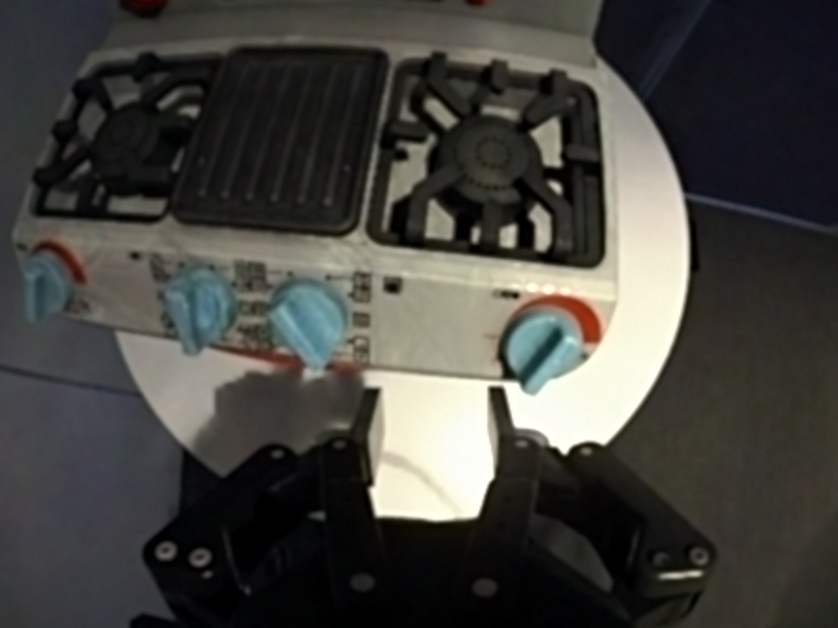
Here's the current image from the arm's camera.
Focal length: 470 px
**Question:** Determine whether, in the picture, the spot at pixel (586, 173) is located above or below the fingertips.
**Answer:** Above

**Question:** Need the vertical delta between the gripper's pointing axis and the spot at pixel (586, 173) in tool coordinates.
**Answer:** Up: 3.5 inches

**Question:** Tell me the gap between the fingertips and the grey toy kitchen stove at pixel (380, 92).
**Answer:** 6.6 inches

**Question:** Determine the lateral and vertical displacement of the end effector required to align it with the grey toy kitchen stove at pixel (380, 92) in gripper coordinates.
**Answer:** Left: 1.2 inches / up: 5.2 inches

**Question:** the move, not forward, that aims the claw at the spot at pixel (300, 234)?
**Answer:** Left: 2.6 inches / up: 2.4 inches

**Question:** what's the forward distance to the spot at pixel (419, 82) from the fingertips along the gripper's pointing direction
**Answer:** 5.1 inches

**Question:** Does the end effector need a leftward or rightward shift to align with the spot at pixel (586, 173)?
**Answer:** Right

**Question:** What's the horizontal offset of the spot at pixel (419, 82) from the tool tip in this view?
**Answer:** Left: 0.4 inches

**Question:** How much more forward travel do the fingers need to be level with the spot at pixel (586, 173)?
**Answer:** 3.6 inches

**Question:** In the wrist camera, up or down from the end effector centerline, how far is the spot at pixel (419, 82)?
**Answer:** Up: 5.6 inches

